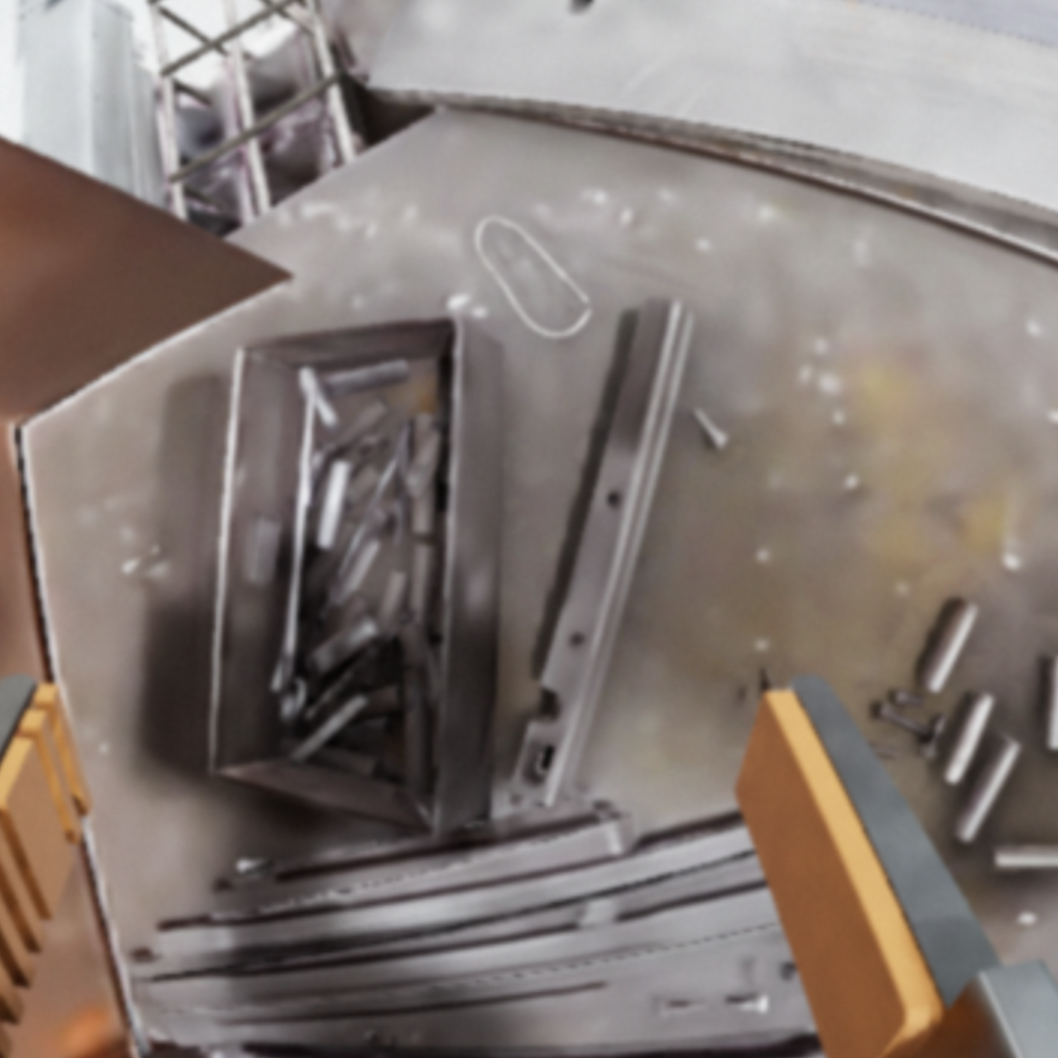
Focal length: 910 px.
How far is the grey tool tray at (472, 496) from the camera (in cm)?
33.4
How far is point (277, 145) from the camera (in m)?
0.633
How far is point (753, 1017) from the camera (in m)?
0.283
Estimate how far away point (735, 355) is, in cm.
29.8
